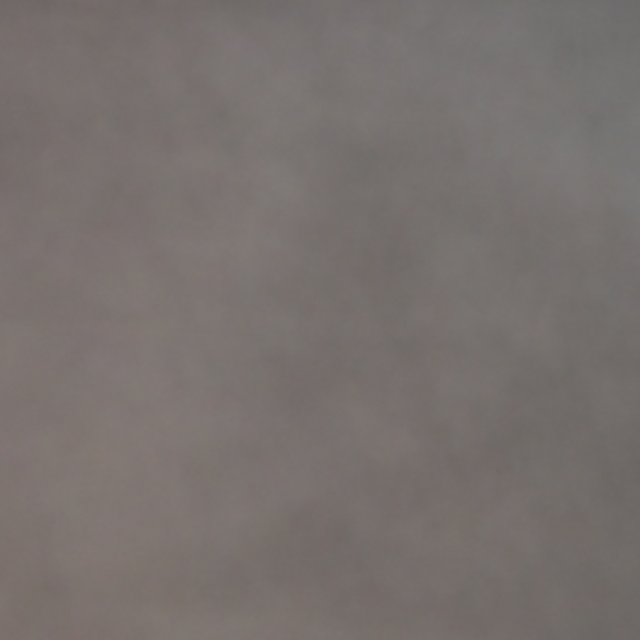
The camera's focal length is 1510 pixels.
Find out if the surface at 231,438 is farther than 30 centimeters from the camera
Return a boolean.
True
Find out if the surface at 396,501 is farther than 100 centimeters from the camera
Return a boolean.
False
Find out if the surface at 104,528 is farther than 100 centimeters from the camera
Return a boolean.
False
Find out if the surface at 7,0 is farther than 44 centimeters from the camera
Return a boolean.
True
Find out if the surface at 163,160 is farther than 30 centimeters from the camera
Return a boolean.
True
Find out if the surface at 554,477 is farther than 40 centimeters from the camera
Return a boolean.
True
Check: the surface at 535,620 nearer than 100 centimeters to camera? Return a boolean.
True
